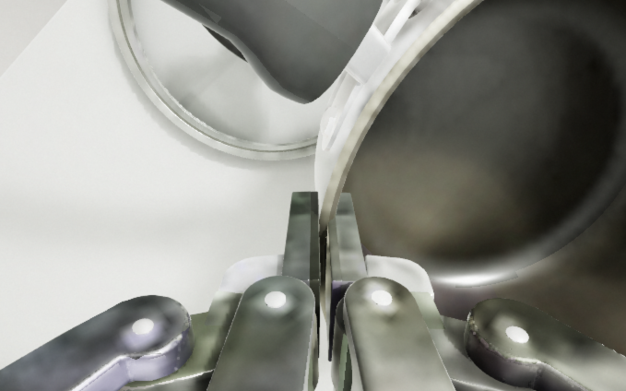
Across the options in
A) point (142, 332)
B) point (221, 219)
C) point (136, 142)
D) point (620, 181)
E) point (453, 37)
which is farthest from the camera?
point (221, 219)

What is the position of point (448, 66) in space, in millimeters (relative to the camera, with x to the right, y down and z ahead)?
(52, -49, 135)

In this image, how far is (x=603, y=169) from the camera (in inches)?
6.21

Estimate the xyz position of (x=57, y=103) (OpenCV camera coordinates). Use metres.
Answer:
(-0.149, -0.054, 0.208)

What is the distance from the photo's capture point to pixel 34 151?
0.724 ft

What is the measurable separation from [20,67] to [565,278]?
0.989ft

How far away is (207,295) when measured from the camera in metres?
0.270

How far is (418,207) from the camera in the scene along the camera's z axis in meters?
0.163

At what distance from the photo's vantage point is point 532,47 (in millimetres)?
133

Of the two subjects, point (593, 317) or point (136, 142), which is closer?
point (593, 317)

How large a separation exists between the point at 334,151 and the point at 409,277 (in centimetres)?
3.6

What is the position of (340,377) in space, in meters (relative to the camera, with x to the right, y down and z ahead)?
(0.005, 0.031, 0.062)

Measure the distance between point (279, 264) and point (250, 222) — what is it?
174 millimetres

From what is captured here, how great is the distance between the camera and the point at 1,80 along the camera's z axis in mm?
202

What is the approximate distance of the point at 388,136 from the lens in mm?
147

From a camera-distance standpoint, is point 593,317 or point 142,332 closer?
point 142,332

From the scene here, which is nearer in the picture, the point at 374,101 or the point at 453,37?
the point at 374,101

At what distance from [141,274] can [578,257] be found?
0.872ft

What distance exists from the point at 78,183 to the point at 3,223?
66 millimetres

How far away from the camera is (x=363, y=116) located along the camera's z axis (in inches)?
2.79

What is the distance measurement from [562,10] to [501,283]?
0.119m

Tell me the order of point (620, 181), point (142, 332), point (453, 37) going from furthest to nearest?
point (620, 181), point (453, 37), point (142, 332)

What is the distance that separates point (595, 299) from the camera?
152mm
